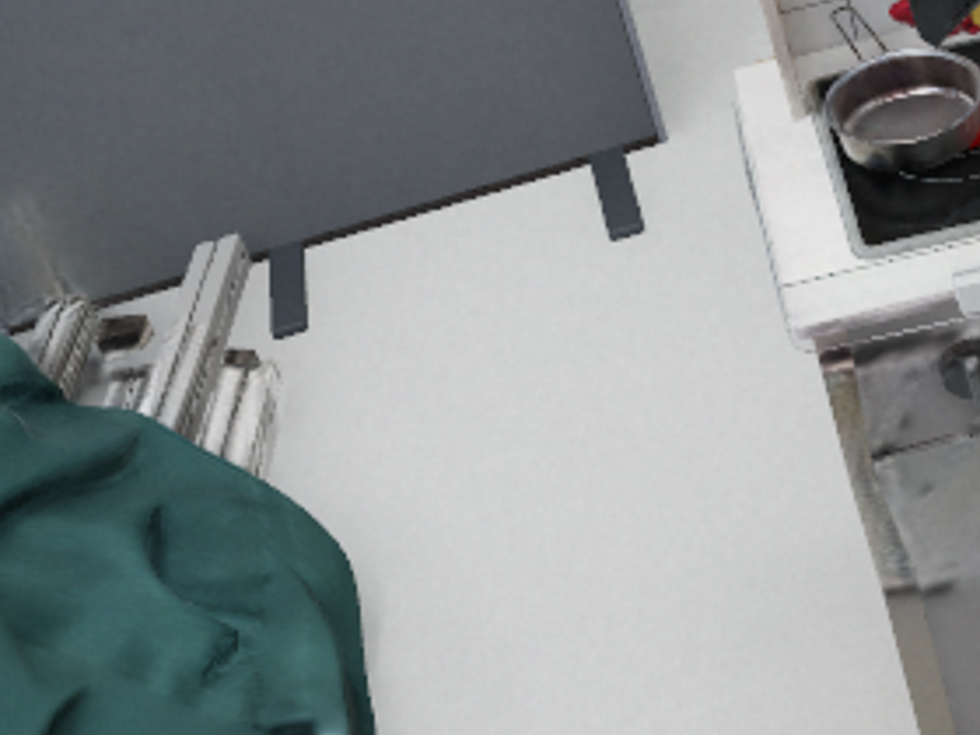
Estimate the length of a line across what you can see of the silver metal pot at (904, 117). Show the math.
Actual span ≈ 9.8 cm
Opposite edges: (840, 79), (976, 138)
Span in the image = √((976 - 840)² + (138 - 79)²) = 148 px
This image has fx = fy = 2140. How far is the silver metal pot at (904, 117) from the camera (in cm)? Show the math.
Depth = focal length × actual span / span in the image = 2140 × 9.8 / 148 = 141.7 cm
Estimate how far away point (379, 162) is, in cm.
233.1
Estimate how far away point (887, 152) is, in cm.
130.7
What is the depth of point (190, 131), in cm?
228.8
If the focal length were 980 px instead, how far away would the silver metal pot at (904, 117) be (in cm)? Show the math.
Depth = focal length × actual span / span in the image = 980 × 9.8 / 148 = 64.9 cm
